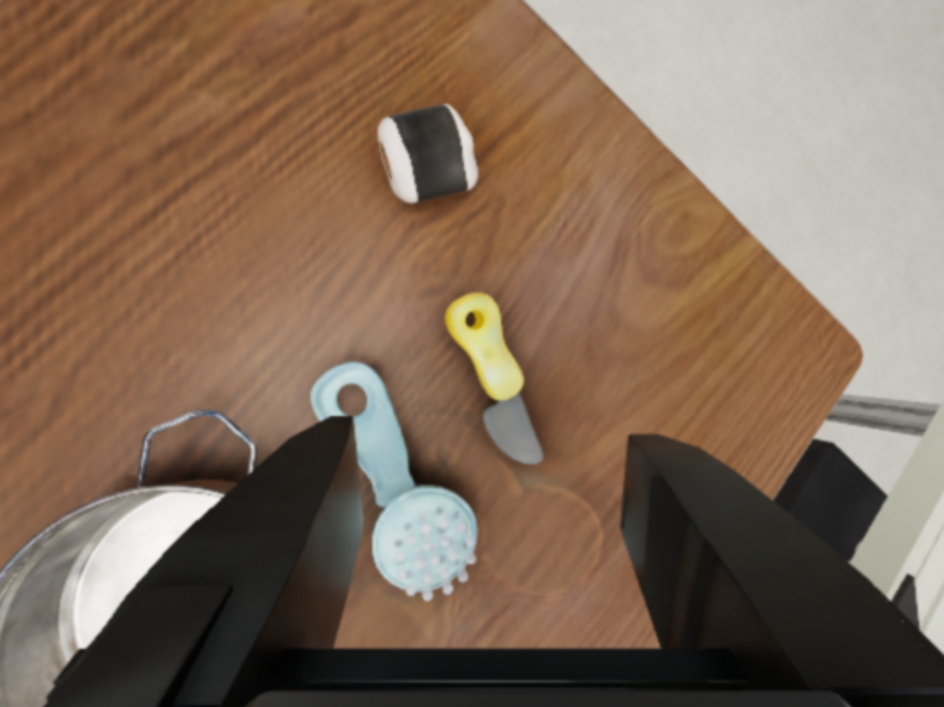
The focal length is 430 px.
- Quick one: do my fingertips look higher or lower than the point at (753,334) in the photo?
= Lower
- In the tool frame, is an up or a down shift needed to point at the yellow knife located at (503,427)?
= down
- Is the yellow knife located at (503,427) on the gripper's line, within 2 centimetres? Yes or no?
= No
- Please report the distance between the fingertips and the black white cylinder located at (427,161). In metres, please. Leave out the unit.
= 0.121
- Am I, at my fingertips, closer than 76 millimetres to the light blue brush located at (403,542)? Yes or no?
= No
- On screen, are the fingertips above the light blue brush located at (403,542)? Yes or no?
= Yes
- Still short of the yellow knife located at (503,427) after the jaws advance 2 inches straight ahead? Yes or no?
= Yes
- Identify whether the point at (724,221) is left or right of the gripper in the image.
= right
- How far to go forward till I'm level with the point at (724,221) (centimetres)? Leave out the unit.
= 15.3
